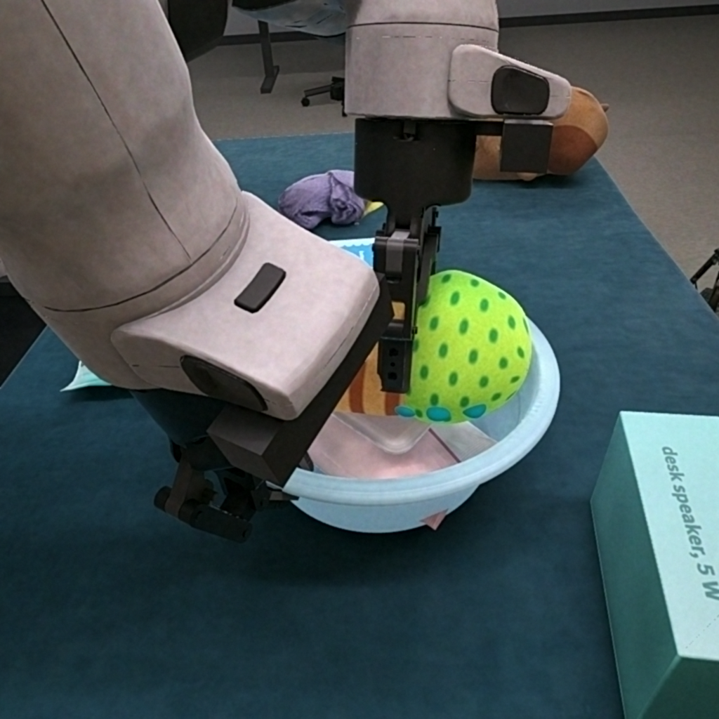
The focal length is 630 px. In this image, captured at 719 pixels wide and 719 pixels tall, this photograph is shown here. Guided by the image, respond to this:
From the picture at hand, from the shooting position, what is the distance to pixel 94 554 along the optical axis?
0.44 m

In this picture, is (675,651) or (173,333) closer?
(173,333)

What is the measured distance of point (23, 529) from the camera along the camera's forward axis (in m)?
0.47

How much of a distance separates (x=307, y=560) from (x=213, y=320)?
266 millimetres

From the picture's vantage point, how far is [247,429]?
0.723 feet

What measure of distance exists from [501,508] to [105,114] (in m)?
0.38

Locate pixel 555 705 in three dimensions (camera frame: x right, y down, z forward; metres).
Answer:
(0.108, 0.191, 0.347)

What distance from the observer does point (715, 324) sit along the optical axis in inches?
24.38

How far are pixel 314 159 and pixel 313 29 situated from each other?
0.65 metres

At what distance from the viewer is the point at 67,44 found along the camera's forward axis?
6.02 inches

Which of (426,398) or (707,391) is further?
(707,391)

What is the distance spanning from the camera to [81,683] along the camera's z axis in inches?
14.62

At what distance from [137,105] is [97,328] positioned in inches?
3.03

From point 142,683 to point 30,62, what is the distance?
345mm

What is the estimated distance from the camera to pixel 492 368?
0.39m

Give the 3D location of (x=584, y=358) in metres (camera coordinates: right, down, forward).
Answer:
(0.211, -0.001, 0.589)

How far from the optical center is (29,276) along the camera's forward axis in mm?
202

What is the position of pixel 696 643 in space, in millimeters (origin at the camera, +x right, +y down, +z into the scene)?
(149, 126, 278)

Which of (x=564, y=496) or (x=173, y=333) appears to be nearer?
(x=173, y=333)

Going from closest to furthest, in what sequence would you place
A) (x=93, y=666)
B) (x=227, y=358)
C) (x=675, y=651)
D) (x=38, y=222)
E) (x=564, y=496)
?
(x=38, y=222) → (x=227, y=358) → (x=675, y=651) → (x=93, y=666) → (x=564, y=496)

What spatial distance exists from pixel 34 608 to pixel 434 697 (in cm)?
26.4

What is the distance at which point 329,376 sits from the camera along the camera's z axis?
8.59 inches

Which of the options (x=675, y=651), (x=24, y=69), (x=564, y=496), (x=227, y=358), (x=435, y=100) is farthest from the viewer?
(x=564, y=496)
